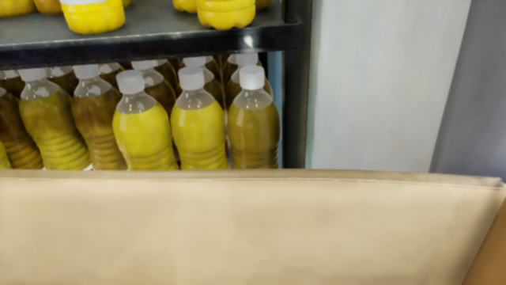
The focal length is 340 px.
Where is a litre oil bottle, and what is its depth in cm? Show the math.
Pixel: (255, 114)
Edge pixels: (227, 128), (281, 127)
Apparent size = sqrt((281 - 227)**2 + (128 - 127)**2) = 54 px
Real size ~ 7.5 cm
Distance = focal length * real size / apparent size = 340 * 7.5 / 54 = 47.2 cm
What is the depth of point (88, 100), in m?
0.502
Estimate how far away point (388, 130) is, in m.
0.241
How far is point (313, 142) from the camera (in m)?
0.475
